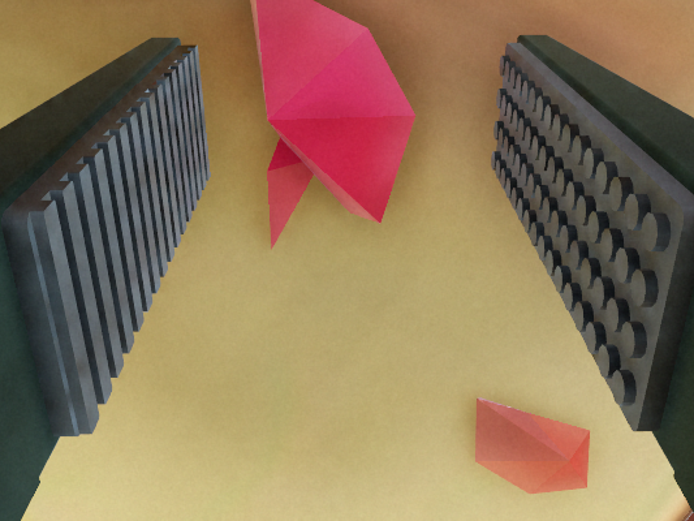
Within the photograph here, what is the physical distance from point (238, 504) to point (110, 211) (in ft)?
0.386

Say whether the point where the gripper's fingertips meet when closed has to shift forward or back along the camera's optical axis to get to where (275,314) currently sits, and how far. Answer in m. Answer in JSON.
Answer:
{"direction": "forward", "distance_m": 0.032}

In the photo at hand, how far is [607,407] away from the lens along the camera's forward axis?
0.535 ft

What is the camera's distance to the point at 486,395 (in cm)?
16.1

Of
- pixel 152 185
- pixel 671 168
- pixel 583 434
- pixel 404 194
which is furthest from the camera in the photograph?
pixel 583 434

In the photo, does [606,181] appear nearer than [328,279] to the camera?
Yes

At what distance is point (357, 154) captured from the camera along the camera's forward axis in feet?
0.415

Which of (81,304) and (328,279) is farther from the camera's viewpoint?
(328,279)

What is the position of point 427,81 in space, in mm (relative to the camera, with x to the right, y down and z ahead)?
(15, -33, 133)

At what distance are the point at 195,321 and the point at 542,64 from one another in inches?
3.42

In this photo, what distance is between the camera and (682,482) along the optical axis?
0.059 m

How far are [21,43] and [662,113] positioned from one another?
10.7cm

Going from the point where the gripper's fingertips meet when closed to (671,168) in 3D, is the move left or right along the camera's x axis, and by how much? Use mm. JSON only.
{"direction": "right", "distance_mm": 27}

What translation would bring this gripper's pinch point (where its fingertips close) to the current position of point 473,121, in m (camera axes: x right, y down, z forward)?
(0.023, -0.001, 0.017)

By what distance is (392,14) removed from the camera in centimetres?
12.8

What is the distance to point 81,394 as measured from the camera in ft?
0.206

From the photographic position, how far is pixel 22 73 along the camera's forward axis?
5.10 inches

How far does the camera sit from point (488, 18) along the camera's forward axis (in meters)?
0.129

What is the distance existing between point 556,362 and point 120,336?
10.9 centimetres

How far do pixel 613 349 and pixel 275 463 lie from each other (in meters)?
0.113

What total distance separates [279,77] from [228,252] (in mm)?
40

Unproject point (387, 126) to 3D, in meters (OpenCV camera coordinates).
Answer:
(0.007, -0.023, 0.127)

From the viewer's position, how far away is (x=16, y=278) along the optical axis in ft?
0.186

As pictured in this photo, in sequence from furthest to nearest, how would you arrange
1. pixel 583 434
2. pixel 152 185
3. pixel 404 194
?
pixel 583 434 → pixel 404 194 → pixel 152 185

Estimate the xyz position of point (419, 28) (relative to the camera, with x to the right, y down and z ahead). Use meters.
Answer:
(0.013, -0.041, 0.129)

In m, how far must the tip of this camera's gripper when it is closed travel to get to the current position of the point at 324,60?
0.009

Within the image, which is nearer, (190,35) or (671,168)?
(671,168)
